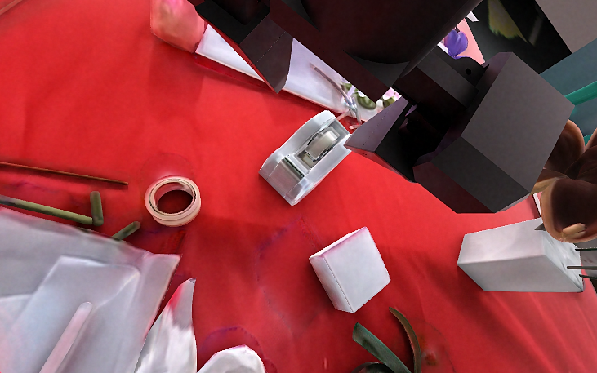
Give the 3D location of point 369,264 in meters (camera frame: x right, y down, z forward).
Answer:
(0.058, 0.064, 0.187)

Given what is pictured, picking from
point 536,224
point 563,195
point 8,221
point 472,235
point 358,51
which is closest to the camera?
point 358,51

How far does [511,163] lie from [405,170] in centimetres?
3.8

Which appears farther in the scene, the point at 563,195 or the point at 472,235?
the point at 472,235

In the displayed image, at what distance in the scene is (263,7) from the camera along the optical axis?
109mm

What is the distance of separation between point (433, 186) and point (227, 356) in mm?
165

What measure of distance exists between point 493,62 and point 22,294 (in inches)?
10.43

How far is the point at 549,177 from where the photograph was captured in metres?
0.172

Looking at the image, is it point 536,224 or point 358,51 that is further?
point 536,224

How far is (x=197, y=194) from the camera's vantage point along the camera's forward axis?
0.180m

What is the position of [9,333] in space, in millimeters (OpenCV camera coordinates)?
(-154, 78, 123)

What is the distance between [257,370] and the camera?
0.160 m

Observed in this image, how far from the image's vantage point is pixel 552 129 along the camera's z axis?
0.086m

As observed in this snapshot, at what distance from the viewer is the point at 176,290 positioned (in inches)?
6.30

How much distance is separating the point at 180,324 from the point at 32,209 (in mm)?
120

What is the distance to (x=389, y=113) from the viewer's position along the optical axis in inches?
5.10

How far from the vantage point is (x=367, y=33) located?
2.53 inches

